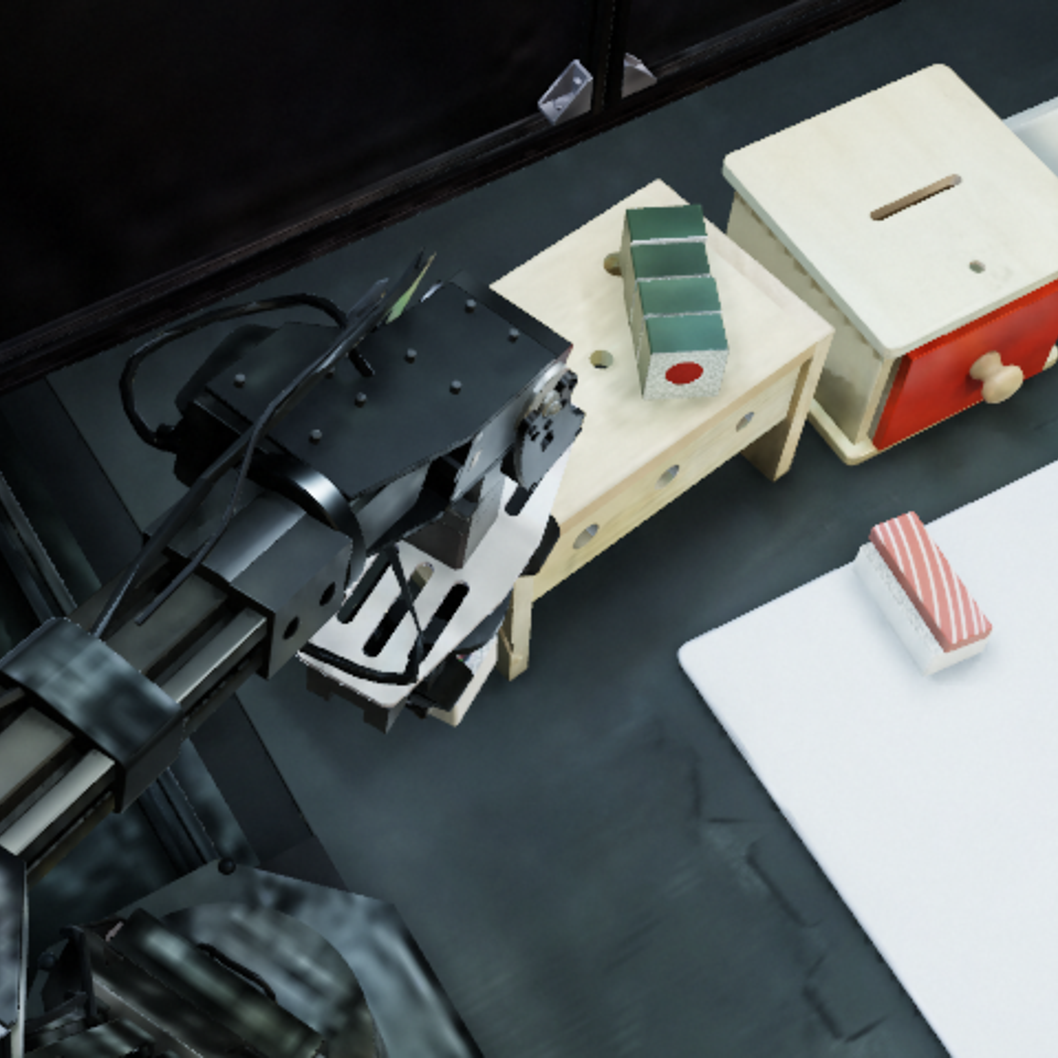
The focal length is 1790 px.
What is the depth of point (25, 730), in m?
0.432
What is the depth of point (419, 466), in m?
0.511
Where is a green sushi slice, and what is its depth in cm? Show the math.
Pixel: (655, 294)
Edges: (632, 320), (720, 303)
Span in pixels = √((720 − 632)² + (320 − 303)²) = 90 px
True span ≈ 4.2 cm
Distance = focal length × true span / span in pixels = 1790 × 4.2 / 90 = 83.5 cm
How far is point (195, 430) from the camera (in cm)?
51.1
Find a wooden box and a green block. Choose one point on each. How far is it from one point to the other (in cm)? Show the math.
Wooden box: pixel (918, 254), depth ≈ 92.8 cm
Green block: pixel (688, 358), depth ≈ 82.5 cm
Gap across the image ≈ 14.6 cm
Depth gap = 92.8 − 82.5 = 10.3 cm
Total distance = √(gap across the image² + depth gap²) = √(14.6² + 10.3²) = 17.9 cm
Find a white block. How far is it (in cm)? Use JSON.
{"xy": [871, 563], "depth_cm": 92.3}
